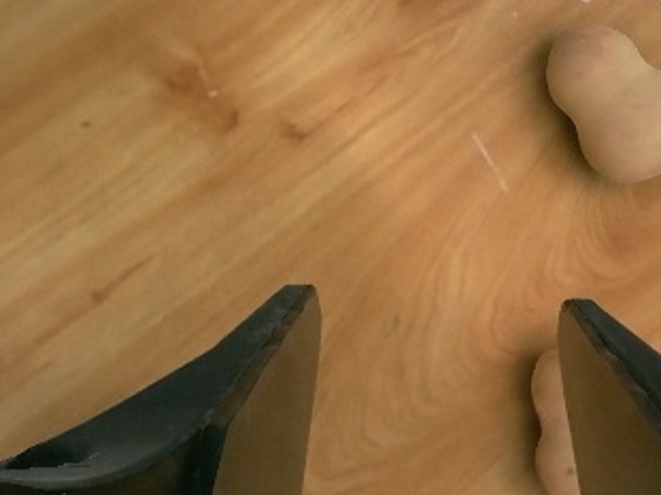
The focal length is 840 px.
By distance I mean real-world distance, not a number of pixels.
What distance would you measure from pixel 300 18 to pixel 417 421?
5.28 inches

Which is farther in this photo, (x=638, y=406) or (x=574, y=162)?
(x=574, y=162)

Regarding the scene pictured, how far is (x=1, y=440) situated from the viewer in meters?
0.243

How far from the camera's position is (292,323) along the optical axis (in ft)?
0.423

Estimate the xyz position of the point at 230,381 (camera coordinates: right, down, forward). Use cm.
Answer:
(-1.2, 1.6, 10.3)

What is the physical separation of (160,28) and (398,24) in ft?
0.248

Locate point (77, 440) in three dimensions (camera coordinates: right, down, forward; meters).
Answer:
(-0.025, 0.019, 0.086)

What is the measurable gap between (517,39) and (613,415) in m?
0.201

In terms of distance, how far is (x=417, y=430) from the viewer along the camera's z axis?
26.3 cm

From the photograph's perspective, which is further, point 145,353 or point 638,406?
point 145,353

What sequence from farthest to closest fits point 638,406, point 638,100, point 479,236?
point 479,236
point 638,100
point 638,406

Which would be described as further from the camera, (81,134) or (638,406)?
(81,134)

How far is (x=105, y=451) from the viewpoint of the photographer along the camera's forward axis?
8.1cm

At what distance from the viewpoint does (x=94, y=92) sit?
0.260 meters

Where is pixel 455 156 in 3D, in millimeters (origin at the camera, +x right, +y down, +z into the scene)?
(42, -30, 277)

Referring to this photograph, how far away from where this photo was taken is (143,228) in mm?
257

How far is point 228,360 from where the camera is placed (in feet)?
0.364

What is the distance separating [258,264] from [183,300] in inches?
0.97

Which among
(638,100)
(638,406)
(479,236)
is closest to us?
(638,406)

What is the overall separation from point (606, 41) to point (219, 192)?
0.425ft

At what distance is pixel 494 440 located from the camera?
0.875 ft

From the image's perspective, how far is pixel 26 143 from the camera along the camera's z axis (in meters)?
0.255
